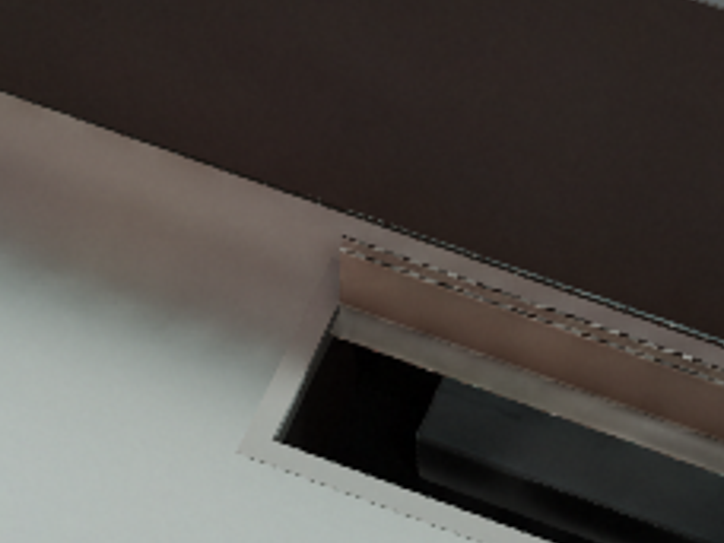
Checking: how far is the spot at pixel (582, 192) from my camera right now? About 2.32 meters
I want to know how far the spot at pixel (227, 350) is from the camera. About 2.43 meters
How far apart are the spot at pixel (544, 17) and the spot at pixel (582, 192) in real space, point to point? About 0.16 meters
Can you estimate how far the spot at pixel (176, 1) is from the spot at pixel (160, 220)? About 0.18 meters
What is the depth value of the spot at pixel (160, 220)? About 2.47 meters
